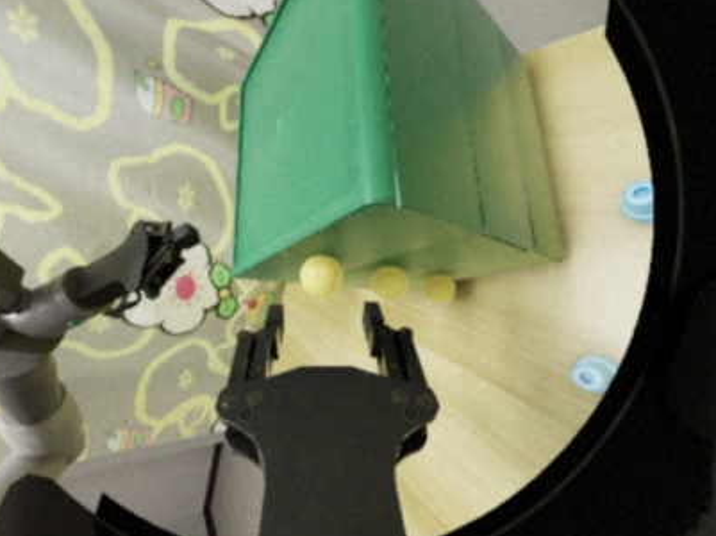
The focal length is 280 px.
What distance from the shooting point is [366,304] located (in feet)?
0.568

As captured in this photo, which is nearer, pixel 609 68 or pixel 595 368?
pixel 595 368

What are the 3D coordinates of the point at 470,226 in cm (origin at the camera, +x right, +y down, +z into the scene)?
(5.8, -2.2, 16.5)

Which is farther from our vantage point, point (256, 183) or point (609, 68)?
point (609, 68)

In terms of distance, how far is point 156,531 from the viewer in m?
0.011

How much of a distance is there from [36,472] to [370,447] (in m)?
0.609

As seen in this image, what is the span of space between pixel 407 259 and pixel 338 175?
0.112 meters

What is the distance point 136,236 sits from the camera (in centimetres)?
26.8

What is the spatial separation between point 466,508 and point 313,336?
33.2 centimetres

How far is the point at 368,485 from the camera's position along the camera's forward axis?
89 millimetres

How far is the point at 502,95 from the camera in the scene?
245 mm

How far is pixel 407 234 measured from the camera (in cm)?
16.6

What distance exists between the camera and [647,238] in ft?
0.793

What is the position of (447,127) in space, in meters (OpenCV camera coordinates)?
(0.047, -0.077, 0.169)

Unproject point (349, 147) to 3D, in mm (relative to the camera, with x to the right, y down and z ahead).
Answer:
(-6, -58, 139)

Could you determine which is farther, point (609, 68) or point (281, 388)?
point (609, 68)

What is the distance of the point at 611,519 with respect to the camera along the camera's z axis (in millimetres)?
13

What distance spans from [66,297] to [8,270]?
4.9 cm

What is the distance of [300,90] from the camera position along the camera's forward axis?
0.187 metres

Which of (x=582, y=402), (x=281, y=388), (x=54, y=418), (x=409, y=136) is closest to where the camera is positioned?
(x=281, y=388)

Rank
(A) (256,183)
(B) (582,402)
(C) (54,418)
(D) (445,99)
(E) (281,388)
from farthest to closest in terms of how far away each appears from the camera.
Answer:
(C) (54,418), (B) (582,402), (A) (256,183), (D) (445,99), (E) (281,388)

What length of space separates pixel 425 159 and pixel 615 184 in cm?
20.3

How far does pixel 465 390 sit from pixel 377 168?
0.928 ft
